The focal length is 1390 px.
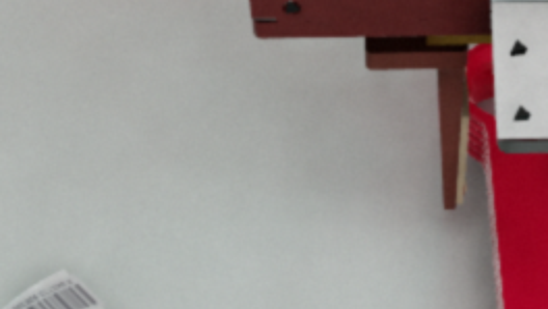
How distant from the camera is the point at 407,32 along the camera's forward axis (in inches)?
13.28

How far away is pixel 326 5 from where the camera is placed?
1.087 ft

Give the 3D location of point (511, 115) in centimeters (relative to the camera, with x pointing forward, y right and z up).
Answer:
(31.7, 5.5, 0.9)

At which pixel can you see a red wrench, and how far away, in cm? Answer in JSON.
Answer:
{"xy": [544, 233], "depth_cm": 38.8}

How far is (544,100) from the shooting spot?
12.50 inches

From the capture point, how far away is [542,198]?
0.396m

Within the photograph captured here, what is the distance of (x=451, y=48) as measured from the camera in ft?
1.136

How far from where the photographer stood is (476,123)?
1.384 ft

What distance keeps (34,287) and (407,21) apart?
0.147 m

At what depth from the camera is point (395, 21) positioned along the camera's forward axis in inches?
13.18

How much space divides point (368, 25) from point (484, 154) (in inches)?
4.06

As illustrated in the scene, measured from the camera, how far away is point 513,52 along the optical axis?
0.320 metres

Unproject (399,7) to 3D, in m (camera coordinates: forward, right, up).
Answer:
(0.331, 0.030, 0.035)
